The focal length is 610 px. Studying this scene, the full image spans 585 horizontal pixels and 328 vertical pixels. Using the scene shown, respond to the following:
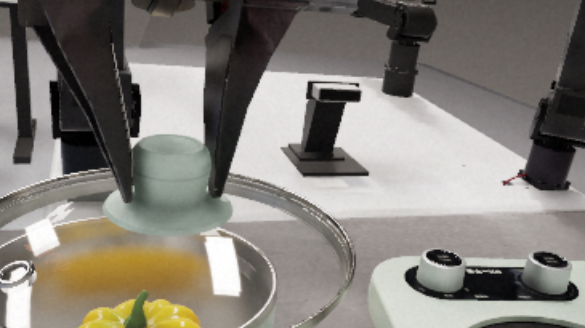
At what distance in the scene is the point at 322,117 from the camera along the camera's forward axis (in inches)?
31.71

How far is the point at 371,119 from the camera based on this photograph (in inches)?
42.15

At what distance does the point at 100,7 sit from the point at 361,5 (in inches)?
49.04

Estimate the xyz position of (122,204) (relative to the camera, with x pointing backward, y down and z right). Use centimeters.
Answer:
(-24.1, 1.6, -6.5)

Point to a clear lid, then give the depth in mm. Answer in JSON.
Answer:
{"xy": [210, 258], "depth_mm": 221}

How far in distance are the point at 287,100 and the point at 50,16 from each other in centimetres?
92.2

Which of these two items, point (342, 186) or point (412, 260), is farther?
point (342, 186)

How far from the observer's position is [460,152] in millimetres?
945

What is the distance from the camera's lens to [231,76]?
0.790 ft

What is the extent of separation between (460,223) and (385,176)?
0.475 ft

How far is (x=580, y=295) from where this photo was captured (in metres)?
0.43

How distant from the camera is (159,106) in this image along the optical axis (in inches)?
39.22

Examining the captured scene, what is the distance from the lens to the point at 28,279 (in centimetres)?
20.8

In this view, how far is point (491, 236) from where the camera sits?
26.16 inches

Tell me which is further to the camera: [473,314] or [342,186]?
[342,186]

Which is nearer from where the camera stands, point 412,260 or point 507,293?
point 507,293

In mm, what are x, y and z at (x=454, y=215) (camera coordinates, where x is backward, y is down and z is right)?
(-715, 62, 196)

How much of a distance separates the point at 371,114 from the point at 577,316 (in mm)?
730
